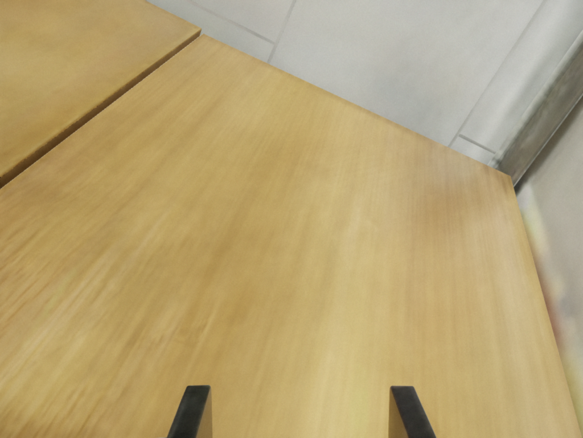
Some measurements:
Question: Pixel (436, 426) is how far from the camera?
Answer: about 39.5cm

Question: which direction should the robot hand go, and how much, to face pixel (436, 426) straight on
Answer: 9.3cm to the right / 11.3cm down

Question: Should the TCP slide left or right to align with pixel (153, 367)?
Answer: left

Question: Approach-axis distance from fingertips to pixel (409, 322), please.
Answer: about 27.9cm

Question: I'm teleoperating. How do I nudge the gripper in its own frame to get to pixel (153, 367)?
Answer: 8.2cm to the left / 5.5cm down / 15.4cm forward

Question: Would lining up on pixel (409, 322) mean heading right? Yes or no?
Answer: yes

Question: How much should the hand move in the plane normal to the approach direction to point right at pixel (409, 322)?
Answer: 9.0cm to the right / 7.2cm down

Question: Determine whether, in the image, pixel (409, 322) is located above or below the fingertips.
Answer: above

